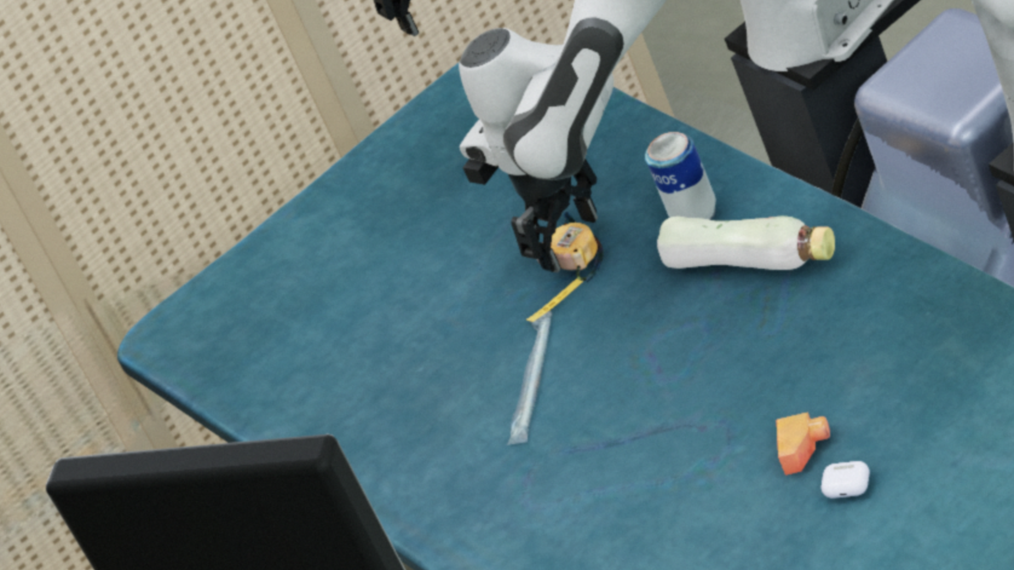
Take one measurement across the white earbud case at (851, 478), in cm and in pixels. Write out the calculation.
Real span: about 5.3 cm
Opposite edges: (821, 482), (868, 477)
Apparent span = sqrt((868 - 821)^2 + (482 - 477)^2) = 47 px
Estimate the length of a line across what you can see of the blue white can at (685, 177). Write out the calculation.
Real span: about 6.2 cm
Opposite edges: (657, 188), (704, 170)
Apparent span = sqrt((704 - 657)^2 + (188 - 170)^2) = 50 px
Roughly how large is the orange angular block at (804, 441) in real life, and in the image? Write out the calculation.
Real span: about 6.5 cm
Opposite edges: (778, 448), (830, 435)
Apparent span = sqrt((830 - 778)^2 + (448 - 435)^2) = 54 px
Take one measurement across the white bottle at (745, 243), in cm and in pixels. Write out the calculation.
Real span: about 19.8 cm
Opposite edges: (657, 243), (810, 243)
Apparent span = 810 - 657 = 153 px
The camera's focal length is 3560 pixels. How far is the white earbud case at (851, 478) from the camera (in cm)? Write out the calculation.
Depth = focal length * real span / apparent span = 3560 * 5.3 / 47 = 401.4 cm
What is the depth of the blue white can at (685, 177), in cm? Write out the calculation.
Depth = focal length * real span / apparent span = 3560 * 6.2 / 50 = 441.4 cm
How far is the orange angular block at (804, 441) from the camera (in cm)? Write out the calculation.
Depth = focal length * real span / apparent span = 3560 * 6.5 / 54 = 428.5 cm
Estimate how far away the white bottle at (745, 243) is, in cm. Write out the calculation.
Depth = focal length * real span / apparent span = 3560 * 19.8 / 153 = 460.7 cm
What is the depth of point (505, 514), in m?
4.204
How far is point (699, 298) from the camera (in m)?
4.369
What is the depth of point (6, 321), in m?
4.946
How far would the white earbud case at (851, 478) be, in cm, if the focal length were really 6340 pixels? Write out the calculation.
Depth = focal length * real span / apparent span = 6340 * 5.3 / 47 = 714.9 cm
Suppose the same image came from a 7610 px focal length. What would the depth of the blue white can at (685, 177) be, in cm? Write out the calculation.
Depth = focal length * real span / apparent span = 7610 * 6.2 / 50 = 943.6 cm
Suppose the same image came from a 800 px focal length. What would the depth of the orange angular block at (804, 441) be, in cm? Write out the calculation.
Depth = focal length * real span / apparent span = 800 * 6.5 / 54 = 96.3 cm
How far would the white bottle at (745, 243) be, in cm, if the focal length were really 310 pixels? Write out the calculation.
Depth = focal length * real span / apparent span = 310 * 19.8 / 153 = 40.1 cm
